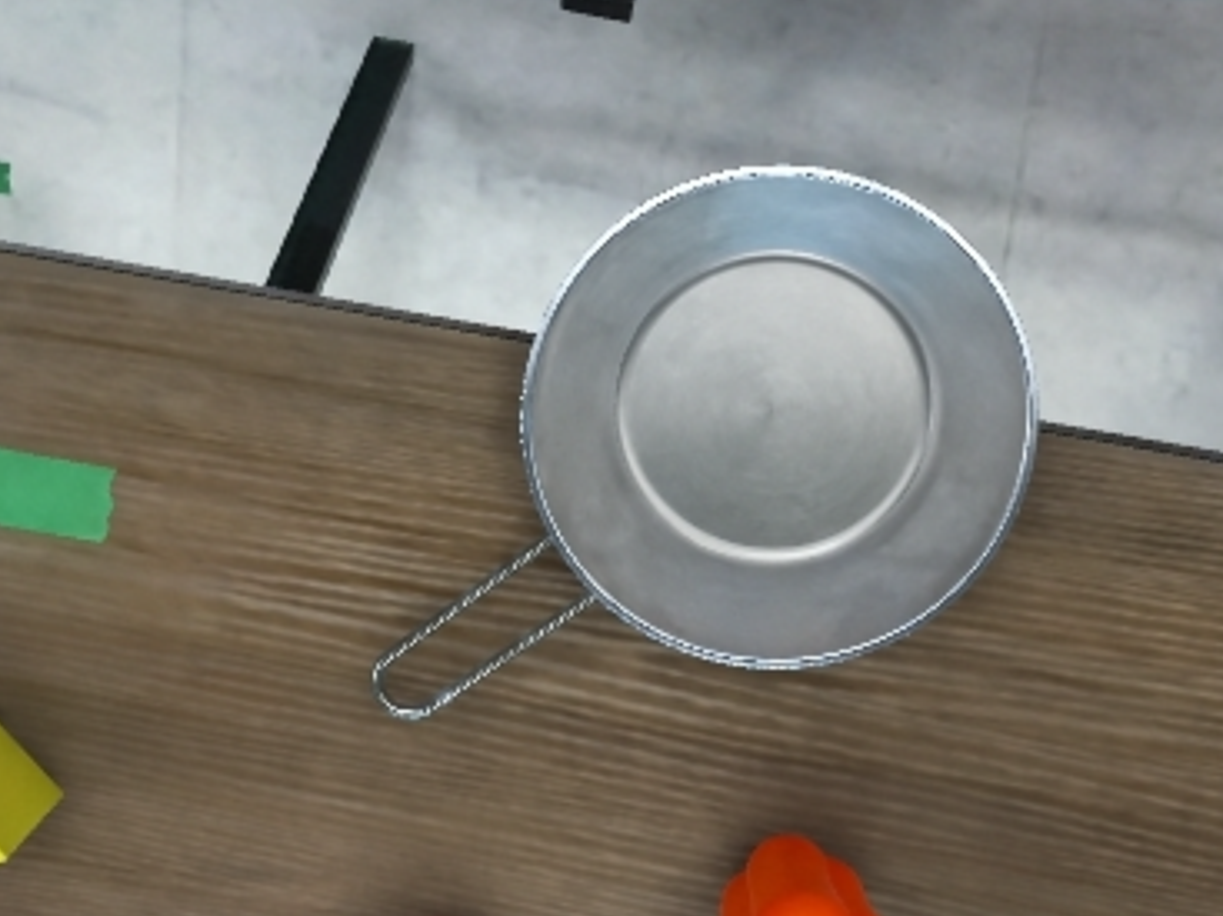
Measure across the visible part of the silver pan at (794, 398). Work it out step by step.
True size ≈ 12.8 cm
Edges: (658, 197), (720, 662)
Size in the image = √((720 − 658)² + (662 − 197)²) = 469 px
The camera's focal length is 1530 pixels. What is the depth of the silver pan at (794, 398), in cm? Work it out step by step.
Distance from the camera = focal length × true size / size in the image = 1530 × 12.8 / 469 = 41.8 cm
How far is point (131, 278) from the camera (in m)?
0.43
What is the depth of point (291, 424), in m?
0.44
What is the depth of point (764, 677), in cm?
44.9
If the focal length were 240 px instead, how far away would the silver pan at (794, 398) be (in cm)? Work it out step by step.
Distance from the camera = focal length × true size / size in the image = 240 × 12.8 / 469 = 6.6 cm
